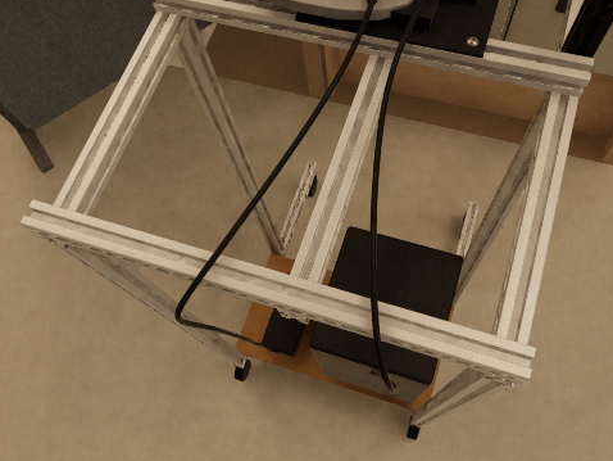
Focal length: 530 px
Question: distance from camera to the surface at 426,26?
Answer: 0.395 m.

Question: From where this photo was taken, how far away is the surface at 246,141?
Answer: 1.209 m.

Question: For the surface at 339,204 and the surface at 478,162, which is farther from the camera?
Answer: The surface at 478,162.

